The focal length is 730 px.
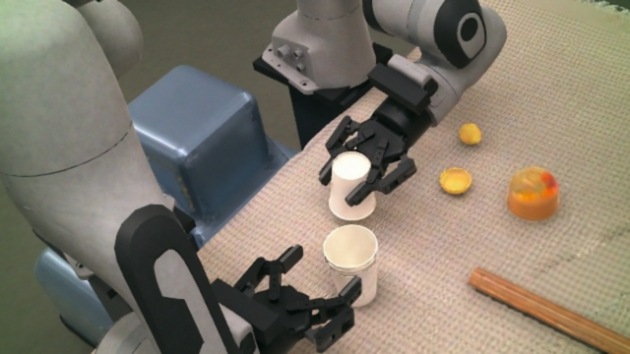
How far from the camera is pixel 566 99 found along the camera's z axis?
1.218 metres

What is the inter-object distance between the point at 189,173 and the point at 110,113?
0.704 m

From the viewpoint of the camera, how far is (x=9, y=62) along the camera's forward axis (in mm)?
489

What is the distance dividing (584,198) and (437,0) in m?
0.370

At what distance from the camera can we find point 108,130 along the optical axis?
0.540 metres

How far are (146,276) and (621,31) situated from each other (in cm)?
108.1

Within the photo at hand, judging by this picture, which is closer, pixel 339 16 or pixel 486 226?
pixel 486 226

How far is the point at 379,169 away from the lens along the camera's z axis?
101.3 cm

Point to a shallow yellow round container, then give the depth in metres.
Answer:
(462, 177), 1.118 metres

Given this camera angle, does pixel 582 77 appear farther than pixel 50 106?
Yes

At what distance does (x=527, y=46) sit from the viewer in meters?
1.328

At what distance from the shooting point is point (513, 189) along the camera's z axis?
1046mm

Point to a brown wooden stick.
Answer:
[565,317]

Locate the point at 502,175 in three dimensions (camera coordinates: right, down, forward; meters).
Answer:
(0.289, -0.002, 1.121)

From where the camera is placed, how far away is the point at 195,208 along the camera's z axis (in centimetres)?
130.5

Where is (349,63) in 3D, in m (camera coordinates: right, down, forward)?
(0.061, -0.199, 1.274)

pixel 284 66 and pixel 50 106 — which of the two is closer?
pixel 50 106

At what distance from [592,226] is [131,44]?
0.674 meters

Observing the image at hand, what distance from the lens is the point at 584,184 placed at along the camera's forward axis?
108.7 cm
